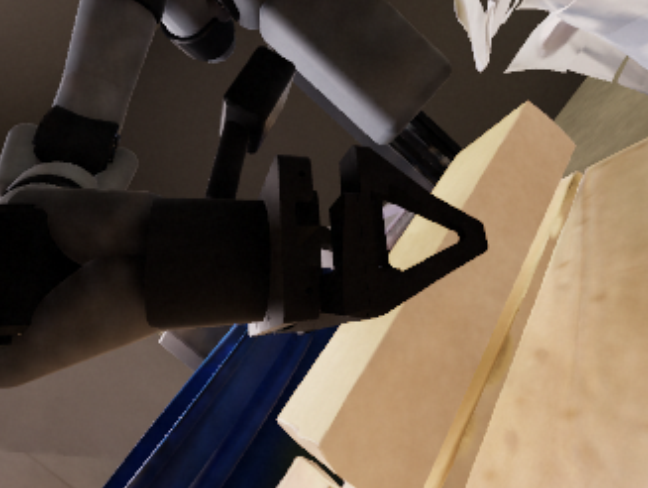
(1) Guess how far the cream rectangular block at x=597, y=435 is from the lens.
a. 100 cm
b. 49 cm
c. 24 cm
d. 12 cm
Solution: d. 12 cm
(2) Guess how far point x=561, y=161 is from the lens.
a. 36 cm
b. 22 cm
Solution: b. 22 cm
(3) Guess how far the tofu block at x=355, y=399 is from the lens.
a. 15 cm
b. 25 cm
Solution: a. 15 cm
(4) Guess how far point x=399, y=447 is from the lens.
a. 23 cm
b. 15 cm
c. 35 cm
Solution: b. 15 cm
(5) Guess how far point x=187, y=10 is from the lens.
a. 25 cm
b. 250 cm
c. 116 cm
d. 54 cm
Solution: d. 54 cm
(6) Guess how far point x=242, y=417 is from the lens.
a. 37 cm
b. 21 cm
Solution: a. 37 cm
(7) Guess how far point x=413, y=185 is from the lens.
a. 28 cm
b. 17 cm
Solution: b. 17 cm
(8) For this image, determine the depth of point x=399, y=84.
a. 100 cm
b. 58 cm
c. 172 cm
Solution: b. 58 cm
